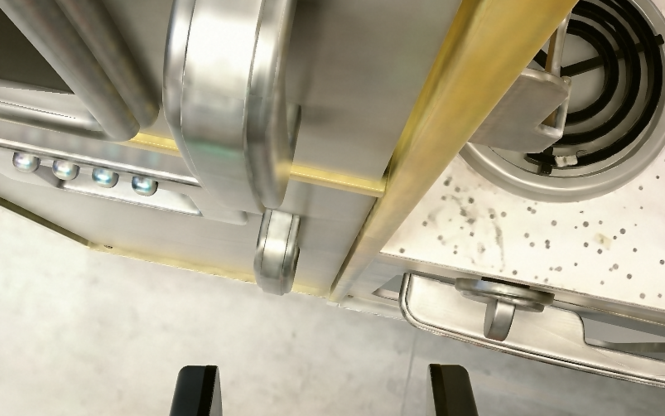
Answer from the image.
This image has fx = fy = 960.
[request] How much distance separates the camera from the oven knob seen at (x=496, y=331)?
[reply] 542 millimetres
[request] distance camera point (x=17, y=136)
[reply] 399 millimetres
[request] What distance separates point (x=17, y=136) from the oven knob seen at (x=496, y=331)?
[reply] 284 millimetres
[request] Note to self: check how much farther point (x=421, y=225) is from the camera than point (x=446, y=384).
[reply] 355 millimetres
[request] From the camera's point of view, is point (x=588, y=255) more than 240 millimetres away?
[reply] Yes
